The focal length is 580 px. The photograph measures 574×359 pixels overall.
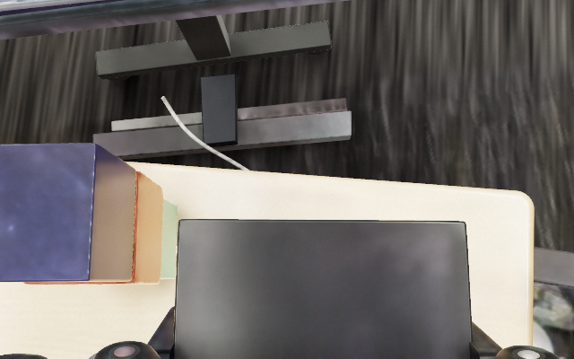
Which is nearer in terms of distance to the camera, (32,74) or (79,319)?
(79,319)

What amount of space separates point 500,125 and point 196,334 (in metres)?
1.356

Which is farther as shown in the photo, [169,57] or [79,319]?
[169,57]

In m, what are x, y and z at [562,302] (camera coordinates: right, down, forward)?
(0.475, 0.211, 1.003)

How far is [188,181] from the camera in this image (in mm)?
356

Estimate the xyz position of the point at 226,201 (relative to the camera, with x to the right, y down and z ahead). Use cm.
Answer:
(-3.7, 1.3, 35.3)

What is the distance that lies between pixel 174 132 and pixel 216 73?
0.186 m

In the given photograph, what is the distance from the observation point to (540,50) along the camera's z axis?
1.395 metres

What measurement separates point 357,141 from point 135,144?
51.6 centimetres

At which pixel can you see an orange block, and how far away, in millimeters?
(146, 216), 274 millimeters

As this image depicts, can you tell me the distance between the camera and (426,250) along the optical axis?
13.1cm

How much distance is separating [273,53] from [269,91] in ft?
0.361

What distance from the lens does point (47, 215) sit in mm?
207

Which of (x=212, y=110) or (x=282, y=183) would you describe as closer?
(x=282, y=183)

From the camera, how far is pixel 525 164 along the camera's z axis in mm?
1351

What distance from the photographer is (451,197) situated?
0.349 meters

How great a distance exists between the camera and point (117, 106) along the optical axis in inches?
55.55

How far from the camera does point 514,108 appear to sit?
137.4cm
